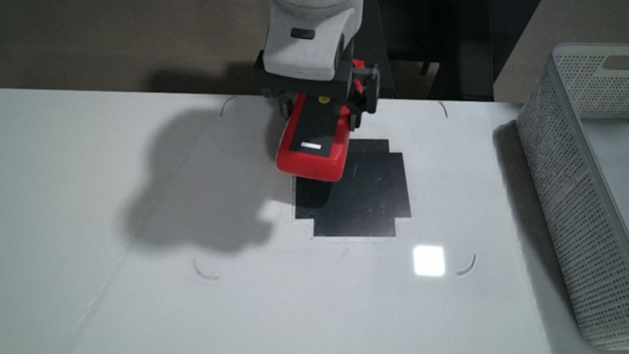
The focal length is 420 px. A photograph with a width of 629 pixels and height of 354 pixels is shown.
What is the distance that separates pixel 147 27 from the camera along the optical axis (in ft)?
5.995

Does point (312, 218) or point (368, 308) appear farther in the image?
point (312, 218)

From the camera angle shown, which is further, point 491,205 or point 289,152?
point 491,205

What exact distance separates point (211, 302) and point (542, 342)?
0.381 meters

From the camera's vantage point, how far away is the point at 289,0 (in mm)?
360

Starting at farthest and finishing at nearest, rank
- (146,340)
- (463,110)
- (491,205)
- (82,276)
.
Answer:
(463,110) → (491,205) → (82,276) → (146,340)

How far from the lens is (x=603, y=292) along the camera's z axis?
0.440 metres

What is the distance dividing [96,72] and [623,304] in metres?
1.823

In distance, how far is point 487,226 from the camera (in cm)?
54.6

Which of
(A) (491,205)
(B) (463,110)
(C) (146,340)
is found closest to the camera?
(C) (146,340)

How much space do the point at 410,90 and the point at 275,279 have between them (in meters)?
1.348

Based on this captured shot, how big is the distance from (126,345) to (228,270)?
0.134 meters

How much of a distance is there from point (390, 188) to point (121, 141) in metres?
0.389

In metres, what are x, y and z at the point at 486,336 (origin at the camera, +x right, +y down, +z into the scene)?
(0.197, 0.182, 0.475)

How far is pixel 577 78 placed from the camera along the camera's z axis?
0.586 meters

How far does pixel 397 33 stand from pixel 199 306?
97.6 centimetres

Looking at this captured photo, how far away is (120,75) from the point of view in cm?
167.8

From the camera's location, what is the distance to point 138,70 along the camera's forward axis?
1694mm

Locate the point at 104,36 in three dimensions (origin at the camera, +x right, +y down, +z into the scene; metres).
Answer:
(-0.904, -0.605, 1.792)

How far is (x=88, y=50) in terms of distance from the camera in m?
1.747

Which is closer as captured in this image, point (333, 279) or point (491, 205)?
point (333, 279)

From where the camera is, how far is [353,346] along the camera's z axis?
46.5 cm

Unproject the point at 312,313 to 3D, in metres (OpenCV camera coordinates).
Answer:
(-0.002, 0.158, 0.482)
